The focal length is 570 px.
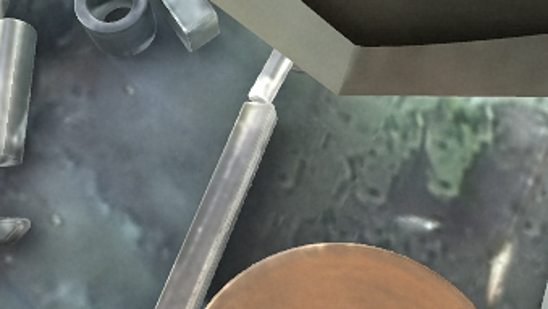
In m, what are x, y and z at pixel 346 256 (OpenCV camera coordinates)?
(0.012, 0.016, 0.090)

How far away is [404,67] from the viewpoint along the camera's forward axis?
2.0cm

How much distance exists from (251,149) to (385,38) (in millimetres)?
121

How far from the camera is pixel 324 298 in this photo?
0.088 m

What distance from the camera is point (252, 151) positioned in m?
0.145

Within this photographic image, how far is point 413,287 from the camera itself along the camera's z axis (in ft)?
0.289

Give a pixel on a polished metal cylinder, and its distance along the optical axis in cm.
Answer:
(5, 151), 15.2 cm

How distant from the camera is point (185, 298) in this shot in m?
0.132

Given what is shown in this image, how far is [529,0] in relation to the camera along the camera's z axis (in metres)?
0.024

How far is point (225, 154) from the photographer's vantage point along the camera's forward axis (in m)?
0.146

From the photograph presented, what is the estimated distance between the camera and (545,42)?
0.055 ft

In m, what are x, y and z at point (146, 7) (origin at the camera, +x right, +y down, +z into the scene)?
(-0.034, -0.039, 0.160)

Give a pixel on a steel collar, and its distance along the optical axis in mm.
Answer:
[91,16], 158 mm

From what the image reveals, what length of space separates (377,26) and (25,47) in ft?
0.517

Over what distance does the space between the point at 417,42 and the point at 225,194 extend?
119mm
